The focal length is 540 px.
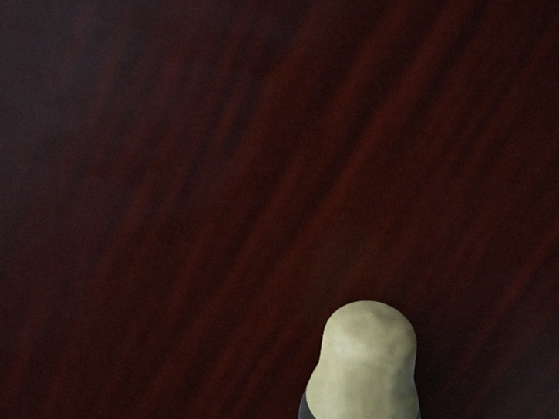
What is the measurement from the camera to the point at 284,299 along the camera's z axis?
11.3cm

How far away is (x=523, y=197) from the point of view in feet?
0.33

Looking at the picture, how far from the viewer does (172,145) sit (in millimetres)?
103

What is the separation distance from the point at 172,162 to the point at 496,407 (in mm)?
87

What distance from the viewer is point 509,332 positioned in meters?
0.11

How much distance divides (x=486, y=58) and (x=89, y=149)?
0.07m

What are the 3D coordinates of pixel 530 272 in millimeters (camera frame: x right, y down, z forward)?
(50, 13, 106)

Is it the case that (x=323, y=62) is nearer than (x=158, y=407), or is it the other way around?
(x=323, y=62)

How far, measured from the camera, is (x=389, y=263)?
0.11 meters

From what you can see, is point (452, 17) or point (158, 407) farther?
point (158, 407)

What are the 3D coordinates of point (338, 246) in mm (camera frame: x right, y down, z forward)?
(12, 7, 107)

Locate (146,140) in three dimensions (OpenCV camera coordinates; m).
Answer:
(-0.025, -0.013, 0.103)

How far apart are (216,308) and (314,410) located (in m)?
0.03

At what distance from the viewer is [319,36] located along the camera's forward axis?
94 mm

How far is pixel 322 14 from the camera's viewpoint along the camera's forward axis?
0.303 ft

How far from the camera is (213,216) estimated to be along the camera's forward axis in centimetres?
10.8

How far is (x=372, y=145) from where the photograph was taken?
10.0cm

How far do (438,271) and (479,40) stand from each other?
0.04 meters

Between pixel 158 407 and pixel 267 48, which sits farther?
pixel 158 407

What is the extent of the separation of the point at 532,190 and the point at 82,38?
87mm
